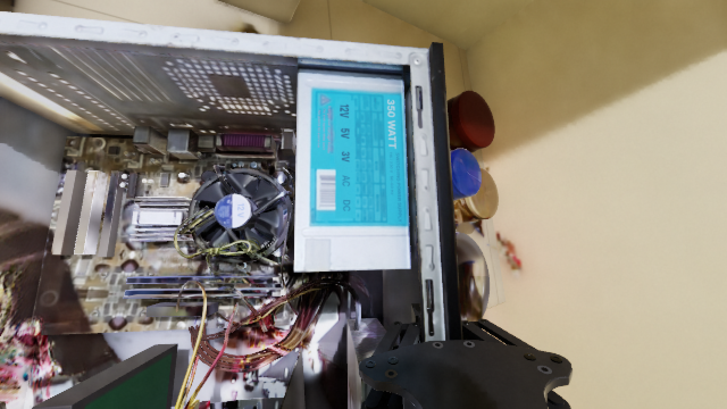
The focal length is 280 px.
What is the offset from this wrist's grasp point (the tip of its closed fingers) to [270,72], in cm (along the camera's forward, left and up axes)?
(1.9, 11.5, 17.5)

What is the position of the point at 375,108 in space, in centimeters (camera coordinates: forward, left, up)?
(18.8, -0.8, 6.5)

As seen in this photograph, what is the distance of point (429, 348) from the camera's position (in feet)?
0.434

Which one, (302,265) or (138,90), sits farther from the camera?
(138,90)

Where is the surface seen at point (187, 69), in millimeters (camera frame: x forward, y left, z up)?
(205, 130, 100)

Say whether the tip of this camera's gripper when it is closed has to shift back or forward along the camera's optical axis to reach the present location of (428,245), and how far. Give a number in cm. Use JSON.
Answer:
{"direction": "back", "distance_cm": 2.7}

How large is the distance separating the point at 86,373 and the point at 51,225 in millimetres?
151

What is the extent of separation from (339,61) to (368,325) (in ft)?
0.762

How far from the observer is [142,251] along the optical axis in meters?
0.288

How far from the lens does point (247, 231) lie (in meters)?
0.265

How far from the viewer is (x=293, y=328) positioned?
0.275 m

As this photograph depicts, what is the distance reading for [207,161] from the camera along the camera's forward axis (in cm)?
31.2

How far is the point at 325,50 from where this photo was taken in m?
0.177

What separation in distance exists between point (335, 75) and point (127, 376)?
0.782 feet

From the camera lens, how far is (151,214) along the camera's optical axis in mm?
271

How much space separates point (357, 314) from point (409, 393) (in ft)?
0.512

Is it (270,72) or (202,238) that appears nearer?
(270,72)

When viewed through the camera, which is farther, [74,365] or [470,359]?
[74,365]

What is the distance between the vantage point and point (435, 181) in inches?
6.71

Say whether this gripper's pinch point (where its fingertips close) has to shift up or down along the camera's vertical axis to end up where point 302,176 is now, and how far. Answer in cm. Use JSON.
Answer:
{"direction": "up", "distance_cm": 9.2}

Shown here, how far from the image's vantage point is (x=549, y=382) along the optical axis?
0.107 metres

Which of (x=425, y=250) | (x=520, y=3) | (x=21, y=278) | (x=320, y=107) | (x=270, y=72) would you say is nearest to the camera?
(x=425, y=250)

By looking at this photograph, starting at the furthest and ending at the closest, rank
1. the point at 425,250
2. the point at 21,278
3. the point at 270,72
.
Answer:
the point at 21,278
the point at 270,72
the point at 425,250

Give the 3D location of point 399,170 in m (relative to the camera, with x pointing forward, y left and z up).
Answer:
(0.182, -0.023, 0.022)

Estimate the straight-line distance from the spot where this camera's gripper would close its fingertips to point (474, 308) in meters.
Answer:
0.488

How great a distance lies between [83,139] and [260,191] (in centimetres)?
21.2

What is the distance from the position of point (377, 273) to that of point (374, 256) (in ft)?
0.534
